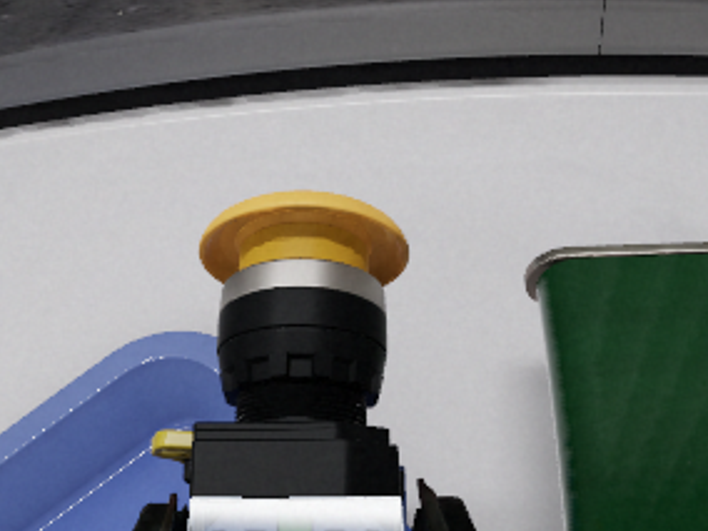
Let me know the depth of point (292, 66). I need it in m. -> 0.404 metres
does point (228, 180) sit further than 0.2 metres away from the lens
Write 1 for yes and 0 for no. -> 1
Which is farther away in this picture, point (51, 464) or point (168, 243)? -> Point (168, 243)
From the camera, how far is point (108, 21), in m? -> 0.353 metres
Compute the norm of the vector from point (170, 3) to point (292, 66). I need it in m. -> 0.081 metres
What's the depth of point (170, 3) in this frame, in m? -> 0.347 metres
